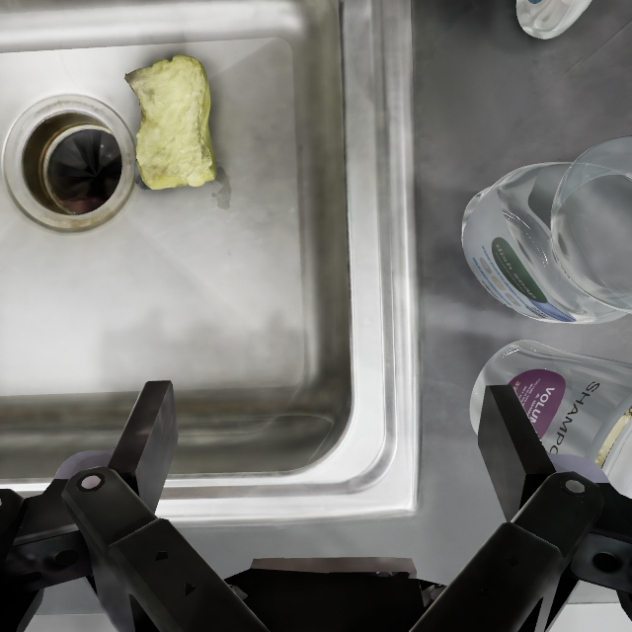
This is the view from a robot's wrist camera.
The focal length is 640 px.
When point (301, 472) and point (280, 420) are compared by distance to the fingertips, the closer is point (301, 472).
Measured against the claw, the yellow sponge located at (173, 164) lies left.
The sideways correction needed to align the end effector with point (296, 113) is two centimetres to the left.
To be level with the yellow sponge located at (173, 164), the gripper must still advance thirty-five centimetres.
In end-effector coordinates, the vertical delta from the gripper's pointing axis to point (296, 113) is one centimetre up.
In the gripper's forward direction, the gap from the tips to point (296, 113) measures thirty-eight centimetres.
